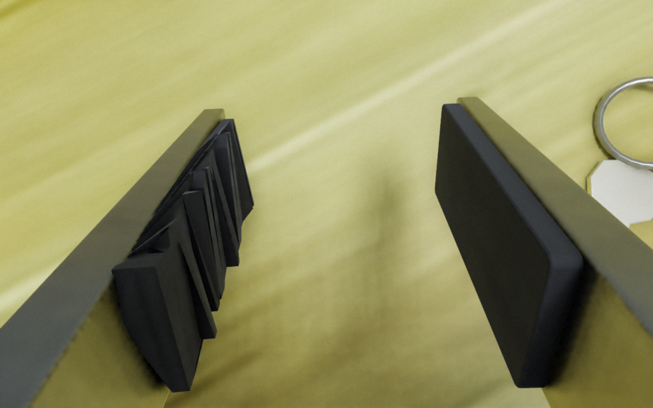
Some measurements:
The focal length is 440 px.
Point [348, 83] has a depth from the camera of thirteen centimetres.
Relative to the camera, point [445, 394] sits at a depth of eleven centimetres.
The real-world distance between point [419, 117] and point [445, 394] is approximately eight centimetres.
In camera coordinates, point [90, 316] has a depth of four centimetres.
Point [423, 367] has a depth from the camera of eleven centimetres.
From the lens, point [418, 337] is about twelve centimetres away.
Measured from the camera, point [419, 117] is thirteen centimetres away.
